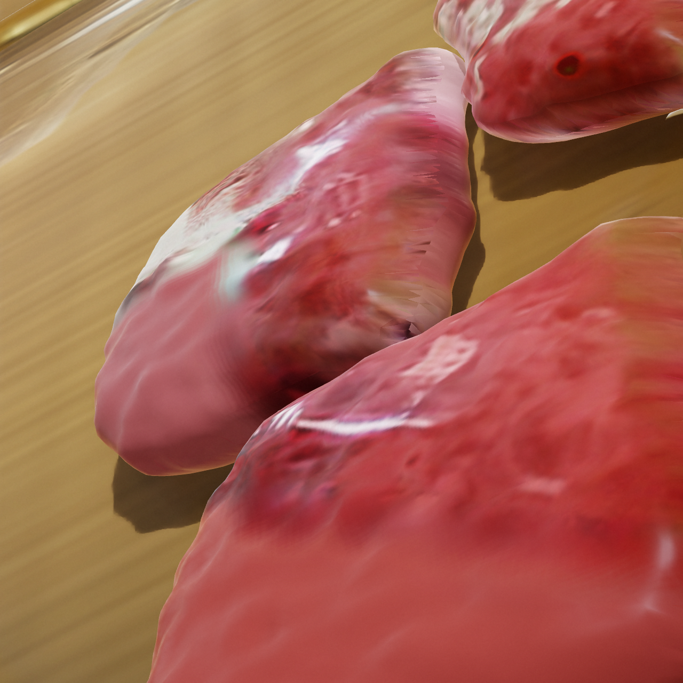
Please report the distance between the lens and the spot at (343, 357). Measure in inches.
33.9
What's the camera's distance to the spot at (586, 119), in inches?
36.4
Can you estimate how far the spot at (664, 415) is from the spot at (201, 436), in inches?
8.9
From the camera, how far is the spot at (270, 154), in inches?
39.2
